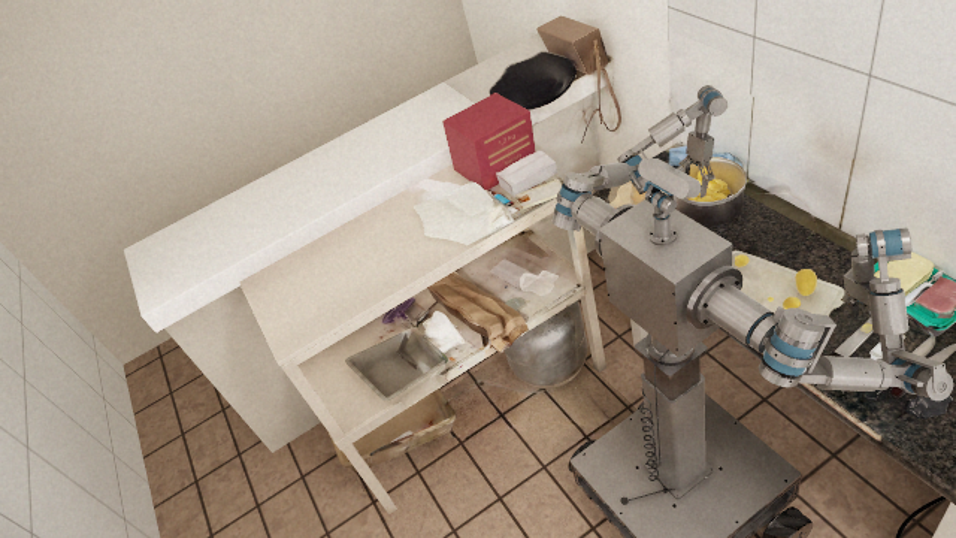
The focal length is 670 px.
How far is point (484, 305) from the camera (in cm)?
272.2
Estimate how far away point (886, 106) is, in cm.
184.5
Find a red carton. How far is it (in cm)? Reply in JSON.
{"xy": [483, 136], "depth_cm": 239.5}
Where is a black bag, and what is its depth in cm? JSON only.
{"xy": [538, 70], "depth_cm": 275.6}
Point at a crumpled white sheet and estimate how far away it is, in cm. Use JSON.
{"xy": [478, 214], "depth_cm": 237.0}
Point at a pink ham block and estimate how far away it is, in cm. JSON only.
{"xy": [940, 301], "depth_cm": 185.8}
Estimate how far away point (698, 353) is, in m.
1.886
